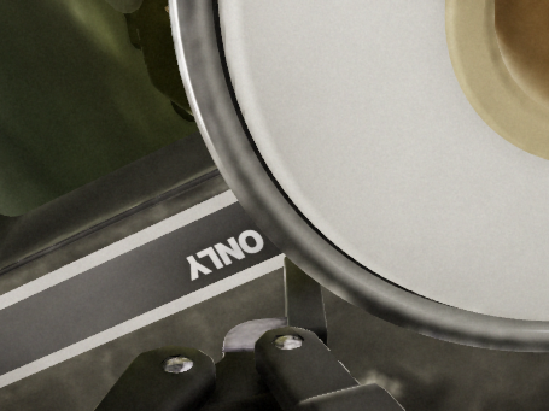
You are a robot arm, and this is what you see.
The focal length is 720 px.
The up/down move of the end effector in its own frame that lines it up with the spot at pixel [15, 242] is 27 mm down.
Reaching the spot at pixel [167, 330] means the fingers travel 73 mm to the left, 52 mm down and 68 mm forward.
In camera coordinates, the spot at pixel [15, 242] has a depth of 263 mm.
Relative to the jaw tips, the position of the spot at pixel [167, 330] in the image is lower.
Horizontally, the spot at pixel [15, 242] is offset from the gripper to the left.
